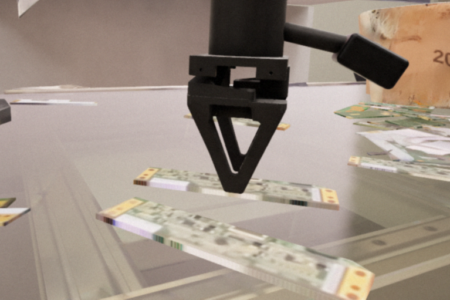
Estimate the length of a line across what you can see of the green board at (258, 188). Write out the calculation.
Physical size ≈ 15.8 cm
Edge pixels: (140, 173), (337, 199)
Size in pixels = √((337 − 140)² + (199 − 173)²) = 199 px
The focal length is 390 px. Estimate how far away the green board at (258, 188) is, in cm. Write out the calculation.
Distance from the camera = focal length × physical size / size in pixels = 390 × 15.8 / 199 = 31.0 cm
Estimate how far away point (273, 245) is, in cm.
21.9
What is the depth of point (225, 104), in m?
0.261
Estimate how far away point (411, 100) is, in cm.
79.3
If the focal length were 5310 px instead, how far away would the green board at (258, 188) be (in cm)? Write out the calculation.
Distance from the camera = focal length × physical size / size in pixels = 5310 × 15.8 / 199 = 421.6 cm
